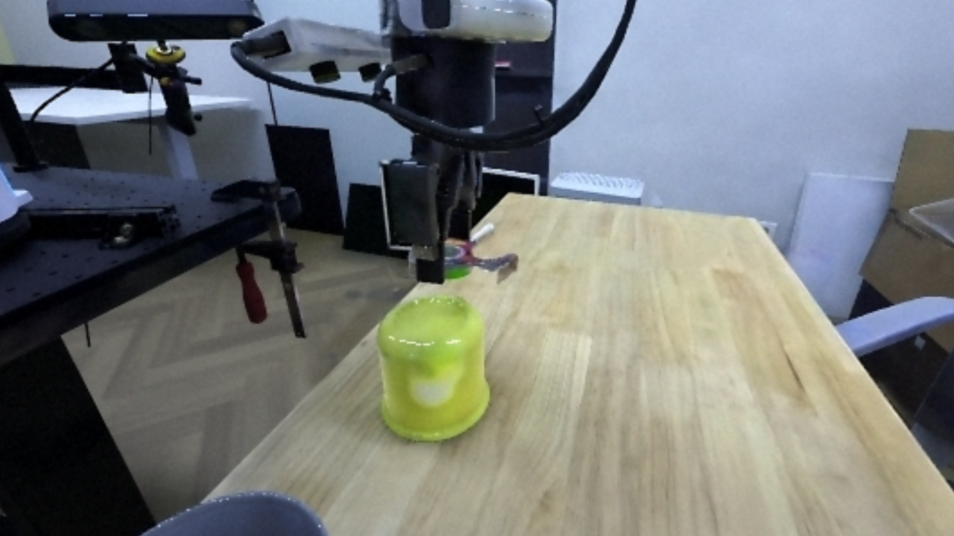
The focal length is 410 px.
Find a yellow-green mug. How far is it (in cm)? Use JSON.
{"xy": [454, 389], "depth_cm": 32.2}
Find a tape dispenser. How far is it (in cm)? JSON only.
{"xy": [488, 276], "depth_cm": 32.7}
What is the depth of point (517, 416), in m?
0.36
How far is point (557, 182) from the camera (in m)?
1.63
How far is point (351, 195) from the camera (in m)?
2.17
